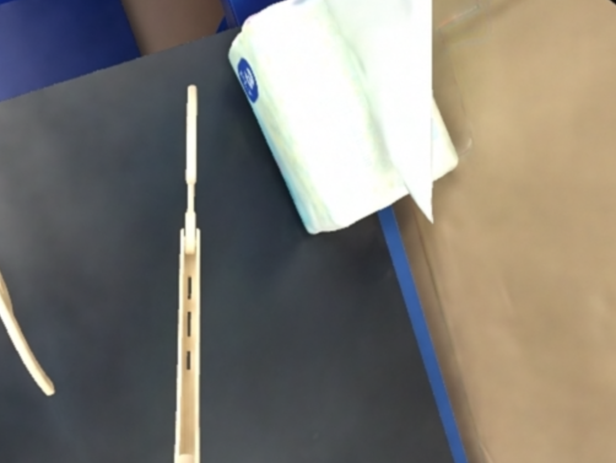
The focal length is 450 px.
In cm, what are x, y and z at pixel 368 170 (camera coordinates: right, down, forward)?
(2.9, -3.4, 29.9)

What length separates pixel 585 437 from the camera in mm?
322

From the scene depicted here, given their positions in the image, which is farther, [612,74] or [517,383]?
[517,383]

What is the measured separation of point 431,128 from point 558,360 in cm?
18.6

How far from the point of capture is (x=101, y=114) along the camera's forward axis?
28.0cm

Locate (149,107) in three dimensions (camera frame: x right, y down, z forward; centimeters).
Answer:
(-10.9, -8.1, 29.5)

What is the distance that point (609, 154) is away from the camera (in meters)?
0.28

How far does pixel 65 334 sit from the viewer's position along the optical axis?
0.26 m

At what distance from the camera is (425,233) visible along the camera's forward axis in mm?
385

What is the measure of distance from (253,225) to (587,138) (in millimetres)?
183

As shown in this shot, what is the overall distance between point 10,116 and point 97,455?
0.23 meters

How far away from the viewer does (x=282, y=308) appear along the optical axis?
0.33 metres

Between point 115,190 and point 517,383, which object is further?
point 517,383

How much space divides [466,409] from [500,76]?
0.828ft

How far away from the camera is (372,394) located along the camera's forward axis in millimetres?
354

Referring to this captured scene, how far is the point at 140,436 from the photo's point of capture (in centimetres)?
27.3

